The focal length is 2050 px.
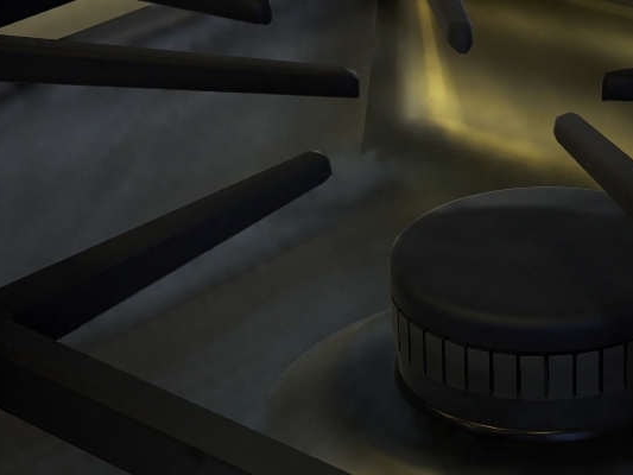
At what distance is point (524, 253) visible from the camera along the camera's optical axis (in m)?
0.40

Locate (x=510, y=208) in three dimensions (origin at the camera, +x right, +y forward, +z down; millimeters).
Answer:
(40, 418, -6)

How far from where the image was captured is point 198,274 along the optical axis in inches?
18.92

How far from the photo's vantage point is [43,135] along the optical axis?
0.47m

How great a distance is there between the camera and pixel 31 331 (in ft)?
0.96

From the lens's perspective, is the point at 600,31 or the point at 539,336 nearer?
the point at 539,336

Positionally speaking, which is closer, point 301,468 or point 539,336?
point 301,468

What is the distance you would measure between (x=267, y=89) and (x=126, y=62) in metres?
0.03

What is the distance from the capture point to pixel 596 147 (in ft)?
1.13

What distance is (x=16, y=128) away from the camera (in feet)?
1.53

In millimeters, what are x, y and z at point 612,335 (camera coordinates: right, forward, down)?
(55, 377, 18)

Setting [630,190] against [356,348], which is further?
[356,348]

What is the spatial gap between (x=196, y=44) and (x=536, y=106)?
0.09 metres

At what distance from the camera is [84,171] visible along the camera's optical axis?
1.558ft

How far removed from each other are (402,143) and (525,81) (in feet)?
0.12

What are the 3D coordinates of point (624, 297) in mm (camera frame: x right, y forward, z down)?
(57, 380, 11)

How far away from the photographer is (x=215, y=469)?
264 mm

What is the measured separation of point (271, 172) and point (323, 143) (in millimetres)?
179

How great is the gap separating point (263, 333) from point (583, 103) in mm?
109

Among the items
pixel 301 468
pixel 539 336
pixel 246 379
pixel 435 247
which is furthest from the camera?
pixel 246 379

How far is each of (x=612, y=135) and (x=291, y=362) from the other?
0.11 metres

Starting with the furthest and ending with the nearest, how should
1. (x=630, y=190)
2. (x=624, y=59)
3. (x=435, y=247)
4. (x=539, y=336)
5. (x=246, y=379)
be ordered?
(x=624, y=59), (x=246, y=379), (x=435, y=247), (x=539, y=336), (x=630, y=190)

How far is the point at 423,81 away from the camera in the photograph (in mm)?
538
